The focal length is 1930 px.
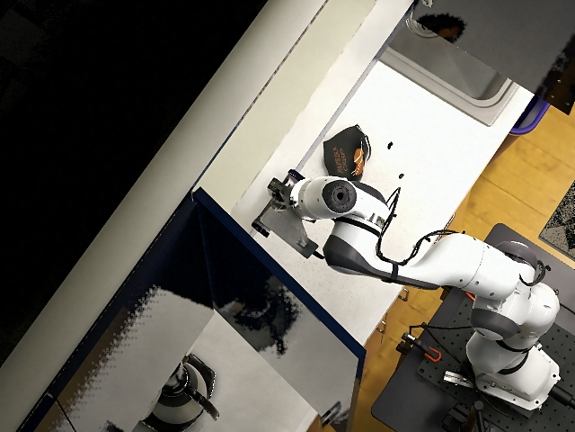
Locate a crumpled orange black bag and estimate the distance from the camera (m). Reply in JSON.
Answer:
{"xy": [347, 158], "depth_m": 4.927}

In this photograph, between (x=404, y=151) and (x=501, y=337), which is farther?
(x=404, y=151)

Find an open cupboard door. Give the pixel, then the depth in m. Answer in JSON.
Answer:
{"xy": [328, 363], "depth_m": 3.679}

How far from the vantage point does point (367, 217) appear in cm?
394.3

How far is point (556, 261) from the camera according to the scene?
16.140ft

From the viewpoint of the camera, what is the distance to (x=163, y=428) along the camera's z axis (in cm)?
477.9

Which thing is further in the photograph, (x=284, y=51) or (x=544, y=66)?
(x=544, y=66)

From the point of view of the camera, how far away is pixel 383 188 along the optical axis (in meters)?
4.969

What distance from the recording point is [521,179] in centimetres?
588.1

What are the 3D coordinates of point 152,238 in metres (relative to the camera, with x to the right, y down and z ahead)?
(-0.243, 0.041, 3.460)

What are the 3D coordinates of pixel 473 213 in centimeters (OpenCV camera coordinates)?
(56.6, -0.7, 585.0)

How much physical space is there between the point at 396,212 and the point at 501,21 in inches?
34.75

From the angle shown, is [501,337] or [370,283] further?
[370,283]

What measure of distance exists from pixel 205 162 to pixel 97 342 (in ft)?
1.240

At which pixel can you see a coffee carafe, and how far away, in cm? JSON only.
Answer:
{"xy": [182, 411], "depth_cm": 469.1}

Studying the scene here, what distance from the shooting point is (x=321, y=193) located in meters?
3.898

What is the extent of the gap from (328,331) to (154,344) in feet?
1.839

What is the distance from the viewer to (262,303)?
3.762 m

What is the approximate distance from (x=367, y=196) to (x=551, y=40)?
21.85 inches

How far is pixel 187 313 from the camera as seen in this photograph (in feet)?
13.152
